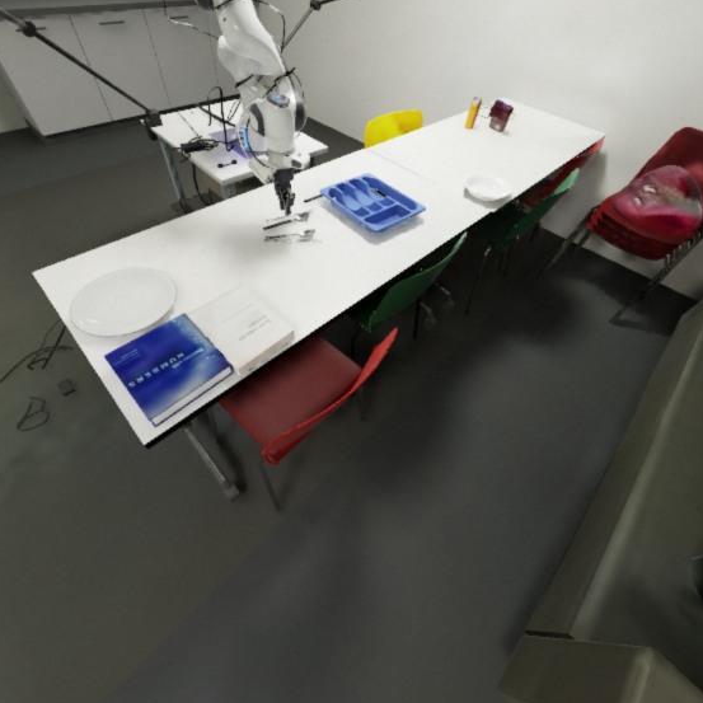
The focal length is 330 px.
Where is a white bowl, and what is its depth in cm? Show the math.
Position in the image: (476, 182)
Opposite edges: (463, 179), (509, 194)
Size in the image = sqrt((509 - 463)**2 + (194 - 179)**2) = 48 px
Actual size ~ 20.7 cm
Distance from the camera = focal length * actual size / size in the image = 330 * 20.7 / 48 = 142.3 cm
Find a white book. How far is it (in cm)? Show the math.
Position in the image: (228, 322)
Opposite edges: (216, 347), (266, 305)
Size in the image = sqrt((266 - 216)**2 + (347 - 305)**2) = 65 px
Actual size ~ 18.4 cm
Distance from the camera = focal length * actual size / size in the image = 330 * 18.4 / 65 = 93.4 cm
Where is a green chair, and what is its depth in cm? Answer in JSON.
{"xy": [388, 304], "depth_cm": 118.0}
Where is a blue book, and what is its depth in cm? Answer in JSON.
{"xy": [167, 359], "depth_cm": 81.9}
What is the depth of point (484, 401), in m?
1.70
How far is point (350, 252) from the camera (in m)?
1.19
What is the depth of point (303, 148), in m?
1.64
